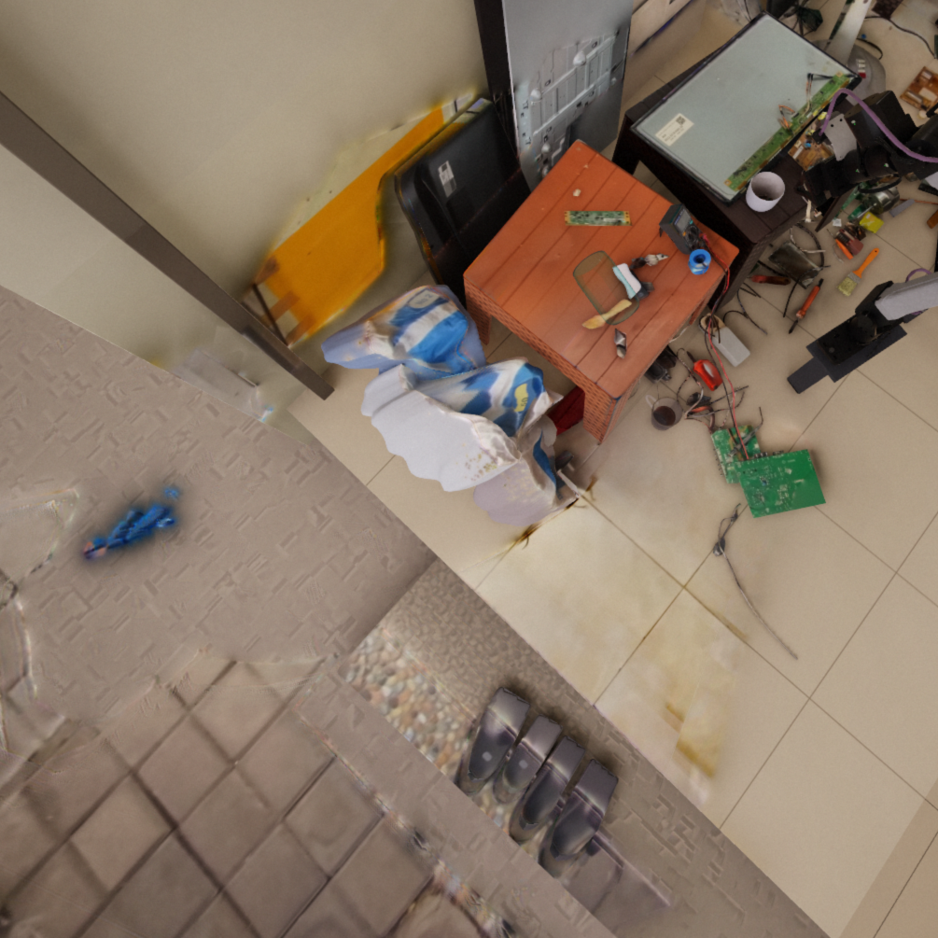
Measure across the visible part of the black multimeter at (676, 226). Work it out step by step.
Actual size ≈ 11.0 cm
Opposite edges: (666, 212), (694, 250)
Size in the image = √((694 − 666)² + (250 − 212)²) = 47 px
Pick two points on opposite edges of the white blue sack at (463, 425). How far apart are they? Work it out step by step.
Actual size ≈ 27.3 cm
Opposite edges: (460, 373), (467, 488)
Size in the image = √((467 − 460)² + (488 − 373)²) = 115 px
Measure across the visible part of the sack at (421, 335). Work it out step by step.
Actual size ≈ 34.7 cm
Opposite edges: (330, 362), (474, 320)
Size in the image = √((474 − 330)² + (362 − 320)²) = 150 px
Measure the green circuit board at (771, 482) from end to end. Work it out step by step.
Actual size ≈ 20.5 cm
Opposite edges: (742, 488), (815, 473)
Size in the image = √((815 − 742)² + (488 − 473)²) = 75 px
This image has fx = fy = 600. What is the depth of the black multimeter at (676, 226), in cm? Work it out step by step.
Depth = focal length × actual size / size in the image = 600 × 11.0 / 47 = 140.4 cm
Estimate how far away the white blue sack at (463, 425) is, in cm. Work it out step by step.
Depth = focal length × actual size / size in the image = 600 × 27.3 / 115 = 142.4 cm
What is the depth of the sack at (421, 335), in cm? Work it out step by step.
Depth = focal length × actual size / size in the image = 600 × 34.7 / 150 = 138.8 cm
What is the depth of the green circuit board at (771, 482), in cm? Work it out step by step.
Depth = focal length × actual size / size in the image = 600 × 20.5 / 75 = 164.0 cm
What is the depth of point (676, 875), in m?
1.545
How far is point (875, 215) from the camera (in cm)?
184.9
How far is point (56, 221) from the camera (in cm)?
80.8
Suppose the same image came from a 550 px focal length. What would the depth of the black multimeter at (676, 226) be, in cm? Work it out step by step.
Depth = focal length × actual size / size in the image = 550 × 11.0 / 47 = 128.7 cm
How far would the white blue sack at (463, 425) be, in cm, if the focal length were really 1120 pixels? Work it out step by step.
Depth = focal length × actual size / size in the image = 1120 × 27.3 / 115 = 265.9 cm
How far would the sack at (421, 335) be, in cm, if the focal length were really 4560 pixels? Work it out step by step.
Depth = focal length × actual size / size in the image = 4560 × 34.7 / 150 = 1054.9 cm
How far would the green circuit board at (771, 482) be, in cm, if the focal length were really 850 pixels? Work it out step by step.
Depth = focal length × actual size / size in the image = 850 × 20.5 / 75 = 232.3 cm
